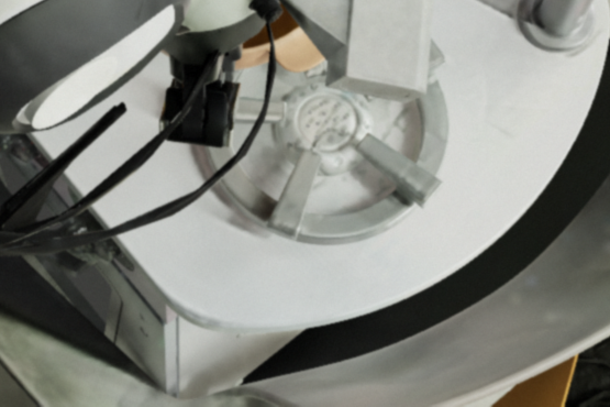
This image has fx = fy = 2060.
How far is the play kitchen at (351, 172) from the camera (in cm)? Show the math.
Real size ≈ 9.1 cm
Endpoints: (317, 82), (375, 235)
Apparent size = √((375 − 317)² + (235 − 82)²) = 164 px
Depth = focal length × real size / apparent size = 2060 × 9.1 / 164 = 114.3 cm
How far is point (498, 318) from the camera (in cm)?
126.9
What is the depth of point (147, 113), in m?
1.11
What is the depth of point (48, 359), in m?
1.31
